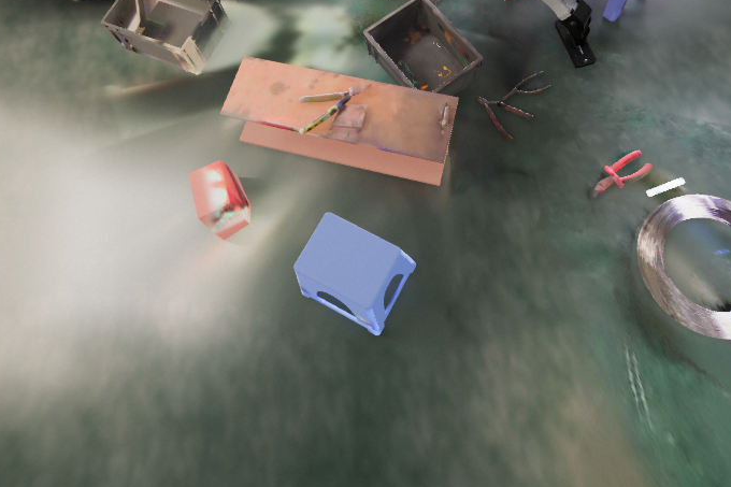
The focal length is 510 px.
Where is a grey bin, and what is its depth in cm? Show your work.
Location: (384, 42)
Edges: (387, 15), (458, 91)
Apparent span = sqrt((458 - 387)^2 + (91 - 15)^2) = 104 px
Real span ≈ 34.9 cm
Depth = focal length * real span / apparent span = 510 * 34.9 / 104 = 171.1 cm
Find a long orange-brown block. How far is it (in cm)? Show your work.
Location: (398, 130)
Edges: (229, 92), (449, 141)
Apparent span = sqrt((449 - 229)^2 + (141 - 92)^2) = 225 px
Real span ≈ 69.3 cm
Depth = focal length * real span / apparent span = 510 * 69.3 / 225 = 157.1 cm
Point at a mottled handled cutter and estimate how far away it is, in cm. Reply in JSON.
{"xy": [360, 85], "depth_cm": 151.8}
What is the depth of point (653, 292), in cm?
143.8
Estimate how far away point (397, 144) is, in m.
1.476
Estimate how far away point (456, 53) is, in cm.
173.7
